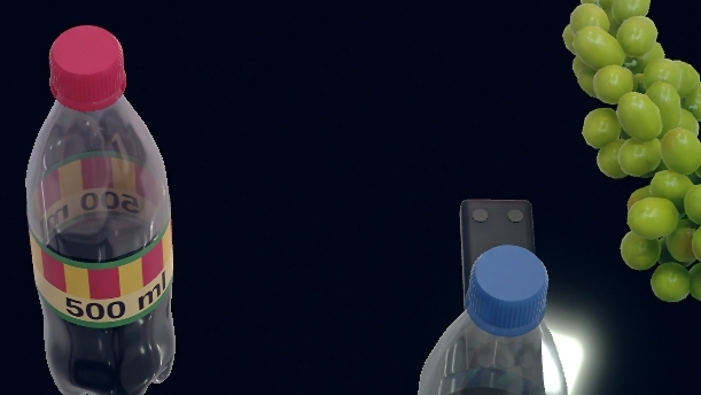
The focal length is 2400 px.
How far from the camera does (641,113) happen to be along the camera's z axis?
3.885 feet

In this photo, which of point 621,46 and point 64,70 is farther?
point 621,46

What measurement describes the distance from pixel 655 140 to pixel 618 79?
39 mm

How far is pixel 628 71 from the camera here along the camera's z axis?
49.50 inches

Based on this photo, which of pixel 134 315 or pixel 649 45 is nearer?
pixel 134 315

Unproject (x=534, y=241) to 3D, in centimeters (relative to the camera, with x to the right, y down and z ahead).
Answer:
(9.3, 2.2, 121.9)

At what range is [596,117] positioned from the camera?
1245 millimetres

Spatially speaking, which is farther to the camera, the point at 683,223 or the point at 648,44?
the point at 648,44

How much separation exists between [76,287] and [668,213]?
0.292 meters

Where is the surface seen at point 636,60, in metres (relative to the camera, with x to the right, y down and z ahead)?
(0.152, -0.073, 1.279)

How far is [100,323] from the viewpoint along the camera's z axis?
1.084 m

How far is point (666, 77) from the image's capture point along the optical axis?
1.226 metres

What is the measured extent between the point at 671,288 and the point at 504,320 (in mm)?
279

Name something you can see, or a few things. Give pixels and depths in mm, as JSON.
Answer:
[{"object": "red cap cola bottle", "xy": [101, 342], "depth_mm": 1098}]

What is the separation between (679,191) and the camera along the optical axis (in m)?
1.169

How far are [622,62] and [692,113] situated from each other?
0.167ft

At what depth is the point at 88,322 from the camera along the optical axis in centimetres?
108.4

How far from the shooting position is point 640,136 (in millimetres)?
1192
